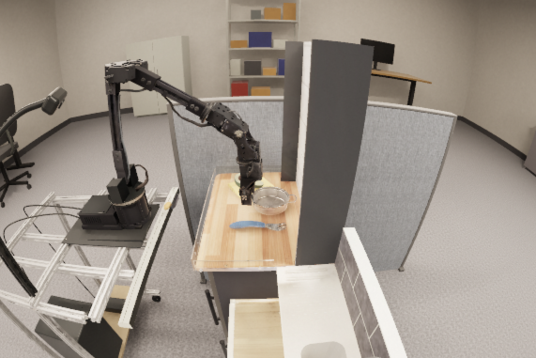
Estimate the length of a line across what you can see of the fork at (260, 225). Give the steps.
Actual size: about 13.0 cm
Edges: (230, 224), (286, 226)
Size in pixels = sqrt((286 - 230)^2 + (226 - 224)^2) = 56 px
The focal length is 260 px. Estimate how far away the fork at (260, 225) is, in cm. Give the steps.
Depth = focal length * actual size / size in pixels = 260 * 13.0 / 56 = 60.4 cm
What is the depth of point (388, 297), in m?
1.109
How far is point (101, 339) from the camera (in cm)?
65.3
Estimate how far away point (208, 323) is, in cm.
99.6
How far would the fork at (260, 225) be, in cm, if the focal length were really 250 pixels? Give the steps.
Depth = focal length * actual size / size in pixels = 250 * 13.0 / 56 = 58.0 cm
